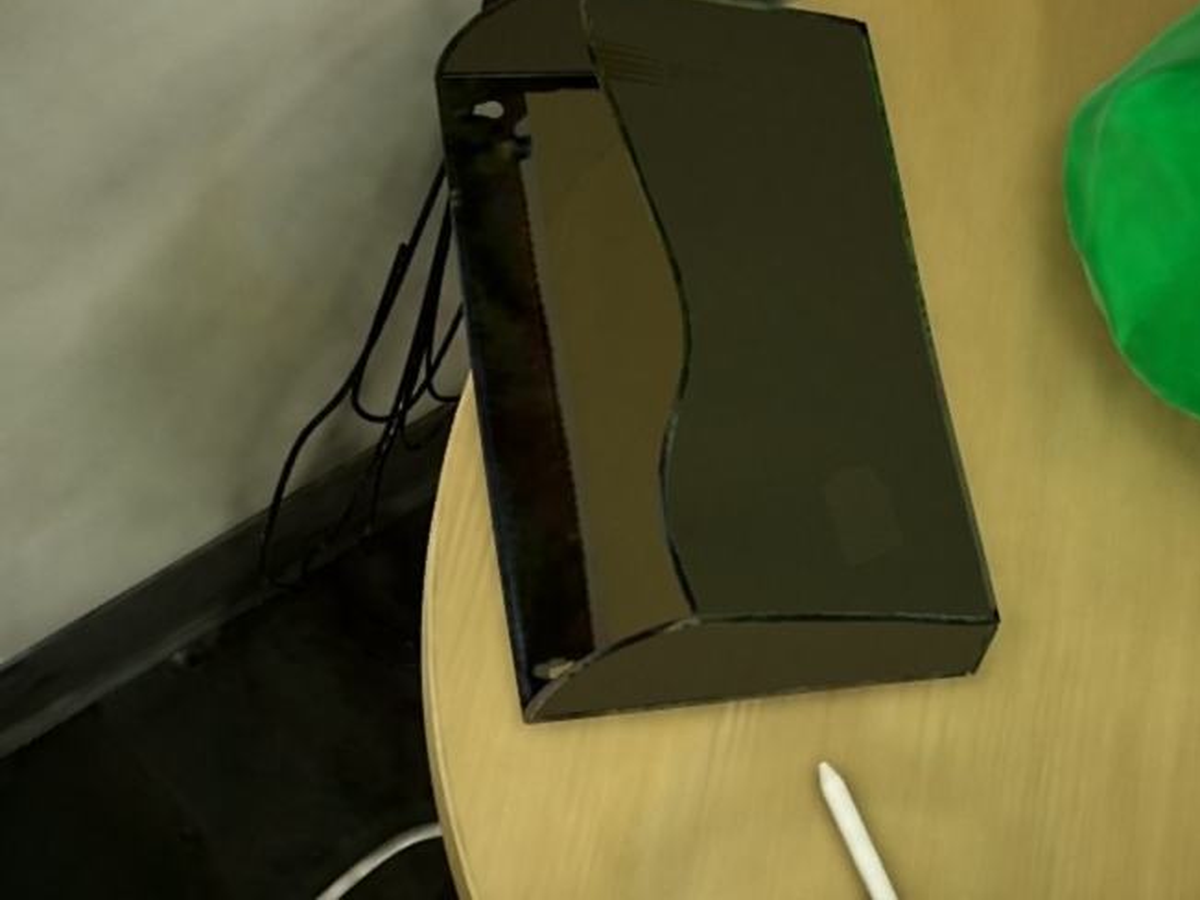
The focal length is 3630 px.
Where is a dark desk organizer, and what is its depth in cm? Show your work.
Position in the image: (699, 144)
Edges: (470, 366), (924, 304)
Size in the image = sqrt((924 - 470)**2 + (366 - 304)**2) = 458 px
Actual size ~ 21.6 cm
Distance from the camera = focal length * actual size / size in the image = 3630 * 21.6 / 458 = 171.2 cm
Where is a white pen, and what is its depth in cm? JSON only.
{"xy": [874, 886], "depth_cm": 159.2}
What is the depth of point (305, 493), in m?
2.395
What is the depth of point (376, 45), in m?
2.002
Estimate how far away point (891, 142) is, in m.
1.758
